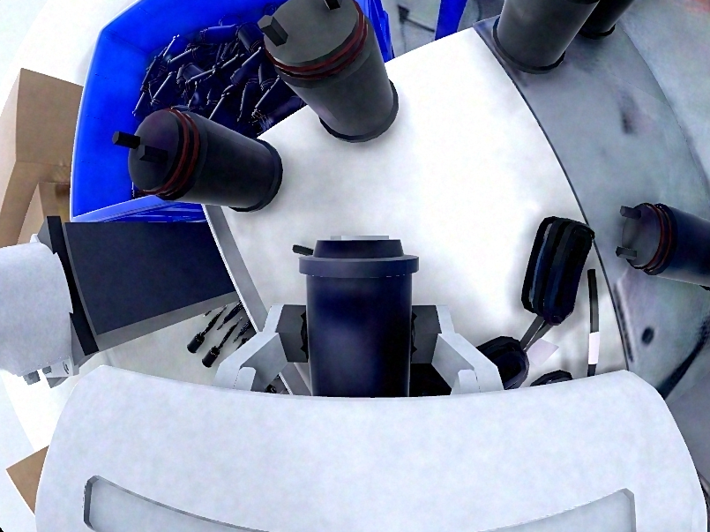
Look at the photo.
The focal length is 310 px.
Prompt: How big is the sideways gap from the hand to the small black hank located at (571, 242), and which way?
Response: right by 10.1 cm

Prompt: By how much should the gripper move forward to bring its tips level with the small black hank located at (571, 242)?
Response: ~2.0 cm

